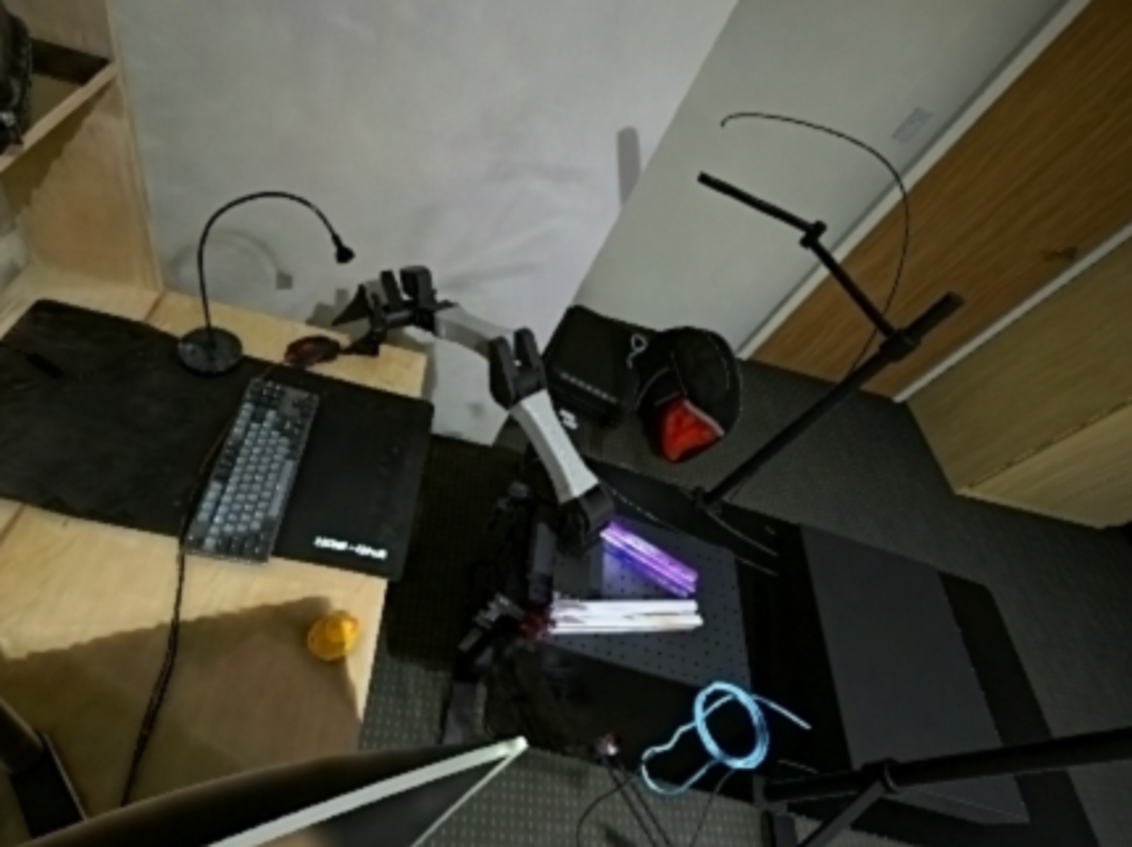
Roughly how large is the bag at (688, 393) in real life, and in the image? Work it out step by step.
Actual size ≈ 53.3 cm
Edge pixels: (677, 326), (699, 457)
Size in the image = √((699 − 677)² + (457 − 326)²) = 133 px
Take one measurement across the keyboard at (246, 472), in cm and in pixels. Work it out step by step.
Actual size ≈ 13.3 cm
Edge pixels: (216, 463), (292, 487)
Size in the image = √((292 − 216)² + (487 − 463)²) = 80 px
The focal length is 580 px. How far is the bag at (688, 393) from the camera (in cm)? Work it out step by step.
Distance from the camera = focal length × actual size ÷ size in the image = 580 × 53.3 ÷ 133 = 232.4 cm
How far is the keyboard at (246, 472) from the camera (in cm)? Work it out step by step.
Distance from the camera = focal length × actual size ÷ size in the image = 580 × 13.3 ÷ 80 = 96.4 cm
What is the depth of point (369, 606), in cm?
96.9
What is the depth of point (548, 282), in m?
1.595
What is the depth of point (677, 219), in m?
2.465
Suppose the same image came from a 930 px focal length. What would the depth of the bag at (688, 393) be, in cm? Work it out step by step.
Distance from the camera = focal length × actual size ÷ size in the image = 930 × 53.3 ÷ 133 = 372.7 cm
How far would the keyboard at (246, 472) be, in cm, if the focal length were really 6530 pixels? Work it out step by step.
Distance from the camera = focal length × actual size ÷ size in the image = 6530 × 13.3 ÷ 80 = 1085.6 cm
